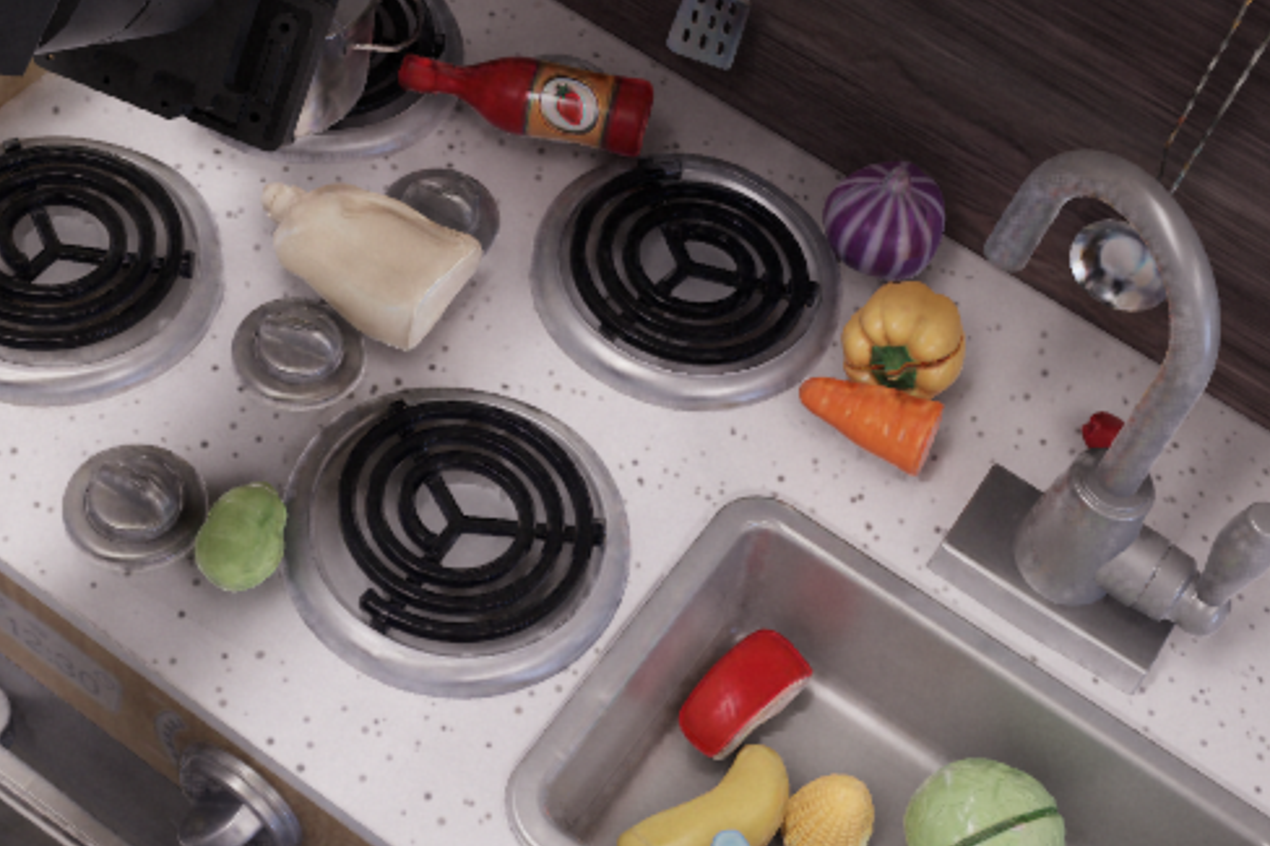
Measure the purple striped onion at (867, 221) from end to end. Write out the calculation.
Actual span ≈ 5.2 cm
Edges: (823, 221), (944, 221)
Span in the image = 944 − 823 = 121 px
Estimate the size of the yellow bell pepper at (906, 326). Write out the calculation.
Actual span ≈ 4.9 cm
Edges: (843, 326), (962, 326)
Span in the image = 962 − 843 = 119 px
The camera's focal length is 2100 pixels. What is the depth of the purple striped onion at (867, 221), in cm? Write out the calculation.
Distance = focal length × actual span ÷ span in the image = 2100 × 5.2 ÷ 121 = 90.2 cm
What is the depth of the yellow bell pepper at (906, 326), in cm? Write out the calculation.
Distance = focal length × actual span ÷ span in the image = 2100 × 4.9 ÷ 119 = 86.5 cm
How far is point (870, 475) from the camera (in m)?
0.862
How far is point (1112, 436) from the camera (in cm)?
86.9
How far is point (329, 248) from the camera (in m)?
0.841
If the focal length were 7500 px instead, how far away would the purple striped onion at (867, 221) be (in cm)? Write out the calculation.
Distance = focal length × actual span ÷ span in the image = 7500 × 5.2 ÷ 121 = 322.3 cm
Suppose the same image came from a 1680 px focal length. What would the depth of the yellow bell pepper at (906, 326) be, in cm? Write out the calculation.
Distance = focal length × actual span ÷ span in the image = 1680 × 4.9 ÷ 119 = 69.2 cm
